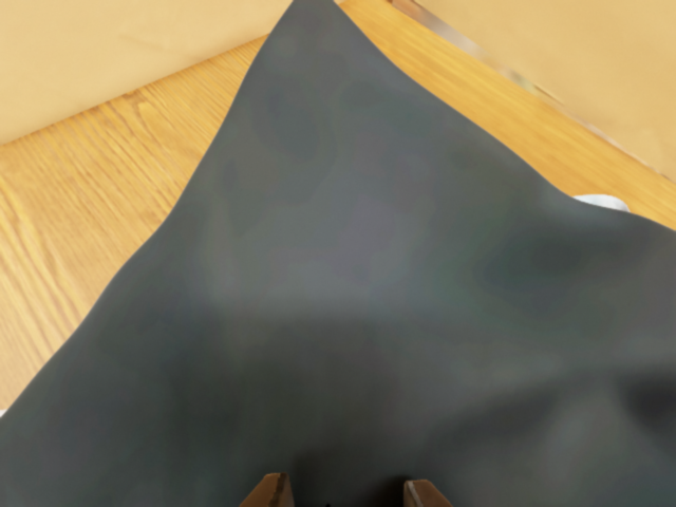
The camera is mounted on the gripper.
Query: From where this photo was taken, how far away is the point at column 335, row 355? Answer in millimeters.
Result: About 101 mm
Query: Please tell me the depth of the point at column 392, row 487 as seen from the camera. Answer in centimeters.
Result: About 9.1 cm
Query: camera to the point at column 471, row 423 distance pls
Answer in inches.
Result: About 3.9 in
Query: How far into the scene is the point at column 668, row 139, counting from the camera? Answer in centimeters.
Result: About 31.3 cm
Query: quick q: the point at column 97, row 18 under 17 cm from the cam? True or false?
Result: False
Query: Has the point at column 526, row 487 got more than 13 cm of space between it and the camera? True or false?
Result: False
